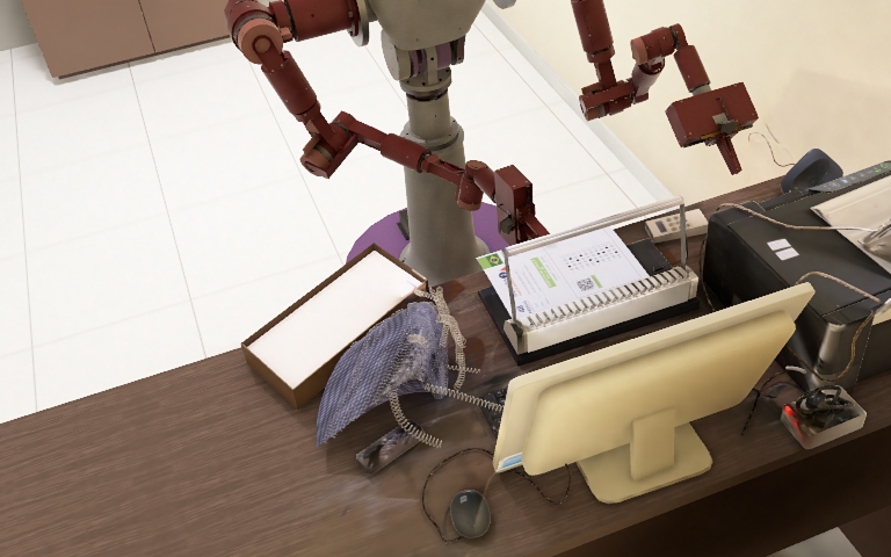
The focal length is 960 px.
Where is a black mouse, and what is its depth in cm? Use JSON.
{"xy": [468, 521], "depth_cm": 142.5}
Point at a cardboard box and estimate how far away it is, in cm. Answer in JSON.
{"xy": [287, 391], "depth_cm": 163.7}
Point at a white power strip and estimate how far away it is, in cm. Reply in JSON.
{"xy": [802, 427], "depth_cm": 149.0}
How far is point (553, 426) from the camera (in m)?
1.297
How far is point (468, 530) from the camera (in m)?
1.422
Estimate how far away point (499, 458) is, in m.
1.448
